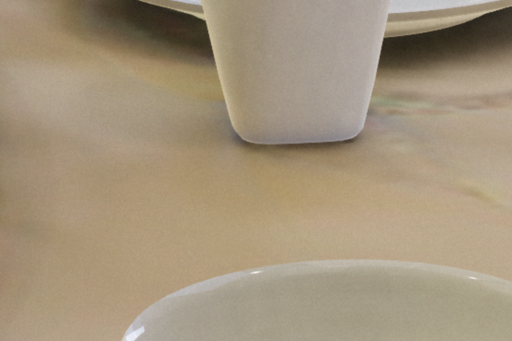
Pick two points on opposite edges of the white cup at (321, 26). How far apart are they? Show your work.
True size ~ 5.8 cm
Edges: (208, 30), (385, 24)
Apparent size = sqrt((385 - 208)**2 + (30 - 24)**2) = 177 px
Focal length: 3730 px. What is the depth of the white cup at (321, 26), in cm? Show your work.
Distance = focal length * true size / apparent size = 3730 * 5.8 / 177 = 122.2 cm
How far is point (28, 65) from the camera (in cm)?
130.7
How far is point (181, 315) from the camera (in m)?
0.975
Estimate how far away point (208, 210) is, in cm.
116.7
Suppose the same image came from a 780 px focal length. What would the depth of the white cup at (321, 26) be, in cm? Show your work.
Distance = focal length * true size / apparent size = 780 * 5.8 / 177 = 25.6 cm
